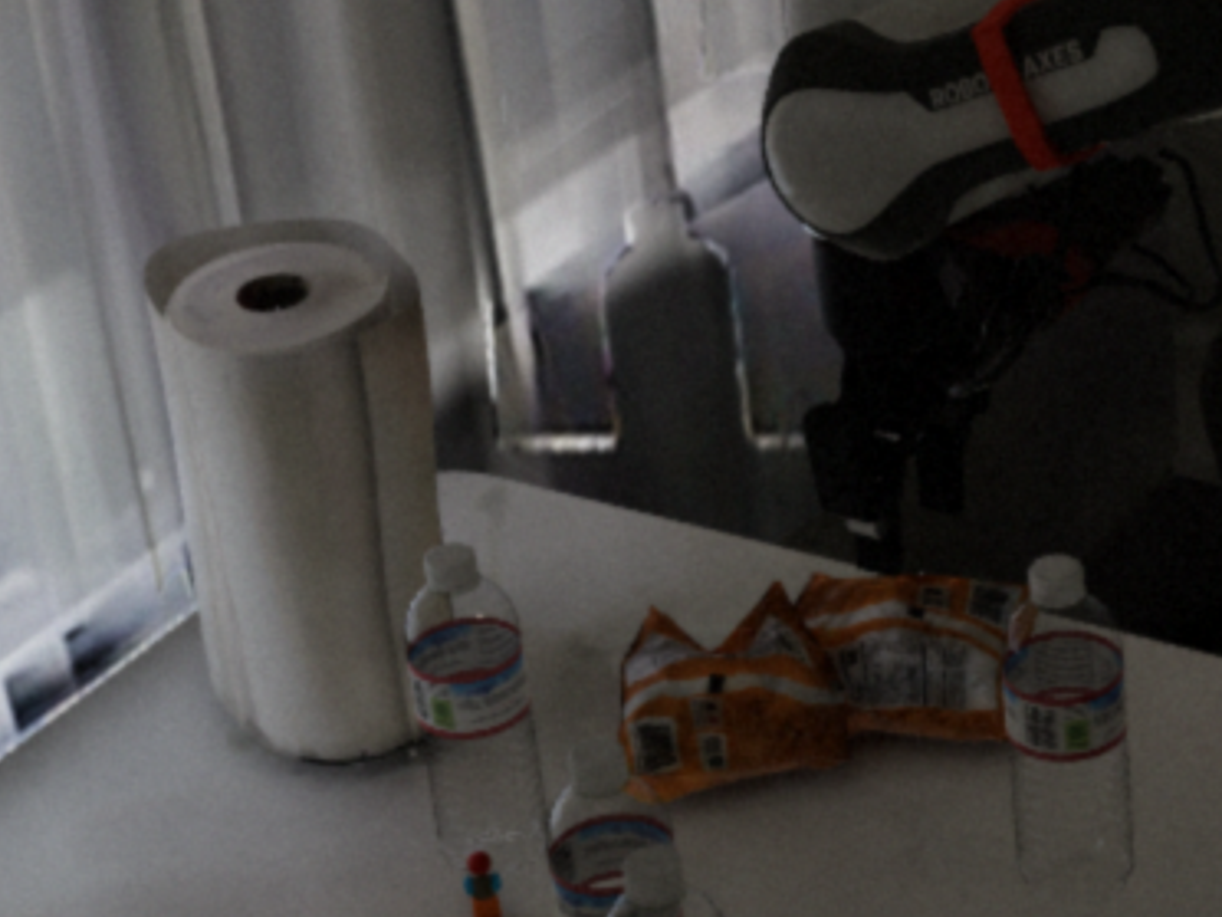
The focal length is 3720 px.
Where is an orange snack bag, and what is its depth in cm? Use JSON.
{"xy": [694, 698], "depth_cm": 211.3}
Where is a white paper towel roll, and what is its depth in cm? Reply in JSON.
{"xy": [264, 451], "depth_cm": 206.7}
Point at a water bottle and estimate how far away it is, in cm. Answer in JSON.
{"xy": [1065, 658], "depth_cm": 189.9}
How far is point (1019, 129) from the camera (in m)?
1.44
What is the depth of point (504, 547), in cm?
237.7
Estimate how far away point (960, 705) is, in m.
2.14
